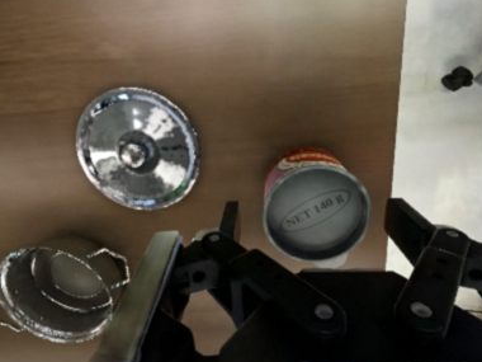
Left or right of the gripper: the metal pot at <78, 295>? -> Left
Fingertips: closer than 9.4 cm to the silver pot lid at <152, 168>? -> Nope
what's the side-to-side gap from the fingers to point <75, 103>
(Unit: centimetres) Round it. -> Left: 17 cm
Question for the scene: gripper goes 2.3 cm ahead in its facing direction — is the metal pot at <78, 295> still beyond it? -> Yep
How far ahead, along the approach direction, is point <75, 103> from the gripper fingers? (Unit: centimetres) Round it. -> 5 cm
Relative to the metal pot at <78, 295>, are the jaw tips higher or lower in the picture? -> Higher
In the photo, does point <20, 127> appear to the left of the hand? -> Yep
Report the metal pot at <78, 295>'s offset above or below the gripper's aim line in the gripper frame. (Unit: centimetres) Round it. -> Down: 12 cm
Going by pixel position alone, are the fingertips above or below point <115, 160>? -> Below
